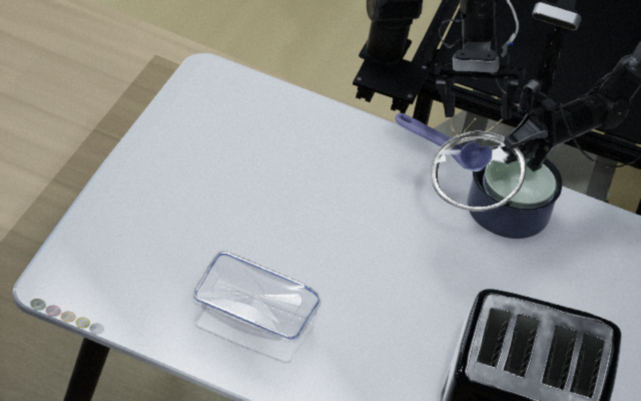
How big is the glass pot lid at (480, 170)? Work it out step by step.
Physical size ~ 16.7 cm
Opposite edges: (430, 170), (525, 170)
Size in the image = 525 - 430 = 95 px
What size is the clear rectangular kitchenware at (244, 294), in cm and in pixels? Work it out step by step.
Physical size ~ 20.7 cm
Opposite edges: (201, 276), (314, 325)
Size in the image = sqrt((314 - 201)**2 + (325 - 276)**2) = 123 px
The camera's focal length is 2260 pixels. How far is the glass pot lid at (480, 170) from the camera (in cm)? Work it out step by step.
Distance from the camera = focal length * physical size / size in the image = 2260 * 16.7 / 95 = 397.3 cm
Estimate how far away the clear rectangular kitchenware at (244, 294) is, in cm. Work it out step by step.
Distance from the camera = focal length * physical size / size in the image = 2260 * 20.7 / 123 = 380.3 cm
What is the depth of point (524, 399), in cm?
358.2
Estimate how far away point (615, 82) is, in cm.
403.1
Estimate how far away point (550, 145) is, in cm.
399.4
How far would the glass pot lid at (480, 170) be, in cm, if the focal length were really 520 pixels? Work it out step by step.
Distance from the camera = focal length * physical size / size in the image = 520 * 16.7 / 95 = 91.4 cm
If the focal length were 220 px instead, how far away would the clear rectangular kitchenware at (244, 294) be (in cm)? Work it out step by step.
Distance from the camera = focal length * physical size / size in the image = 220 * 20.7 / 123 = 37.0 cm
